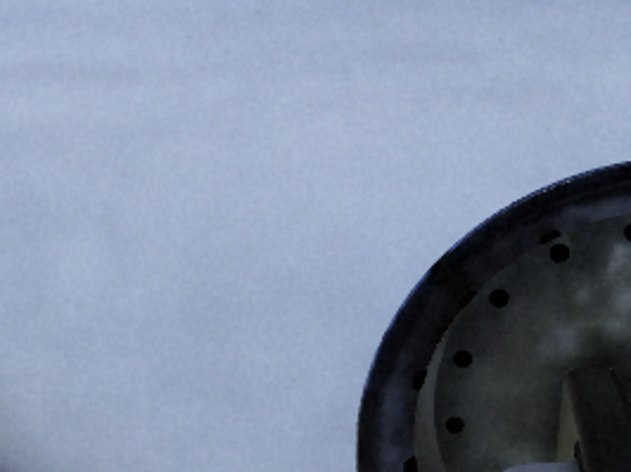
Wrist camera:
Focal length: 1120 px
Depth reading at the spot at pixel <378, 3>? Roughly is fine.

It's roughly 0.25 m from the lens.

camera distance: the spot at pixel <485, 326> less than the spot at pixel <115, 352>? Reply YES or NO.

YES

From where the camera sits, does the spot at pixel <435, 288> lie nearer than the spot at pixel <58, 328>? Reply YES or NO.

YES

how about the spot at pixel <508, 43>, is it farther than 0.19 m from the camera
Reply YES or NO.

YES

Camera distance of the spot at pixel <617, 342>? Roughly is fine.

I'd say 0.16 m.

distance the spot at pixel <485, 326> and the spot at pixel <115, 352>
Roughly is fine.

roughly 0.13 m

